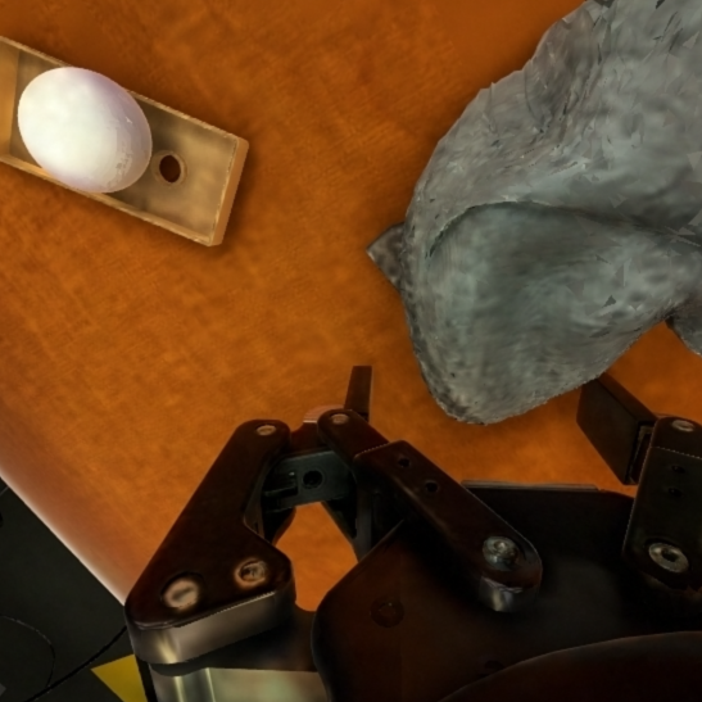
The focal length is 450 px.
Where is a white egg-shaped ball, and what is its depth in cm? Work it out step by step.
Position in the image: (68, 135)
Edges: (45, 169), (125, 89)
Size in the image = √((125 - 45)² + (169 - 89)²) = 113 px
True size ≈ 3.5 cm
Depth = focal length × true size / size in the image = 450 × 3.5 / 113 = 13.9 cm
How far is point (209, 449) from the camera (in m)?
0.204
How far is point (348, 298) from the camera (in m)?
0.175
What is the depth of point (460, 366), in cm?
13.2
